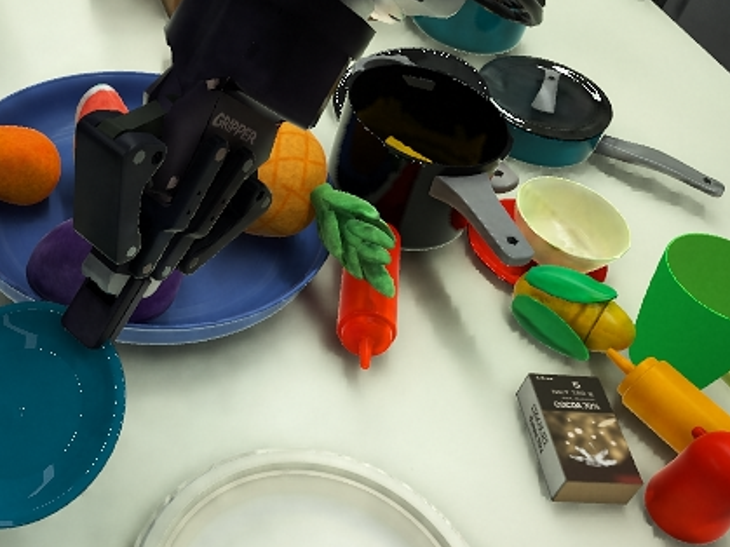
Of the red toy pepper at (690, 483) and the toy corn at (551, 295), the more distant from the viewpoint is the toy corn.
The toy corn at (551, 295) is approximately 0.051m in width.
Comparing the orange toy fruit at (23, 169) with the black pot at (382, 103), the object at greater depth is the black pot.
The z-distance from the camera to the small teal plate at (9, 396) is 0.403m.
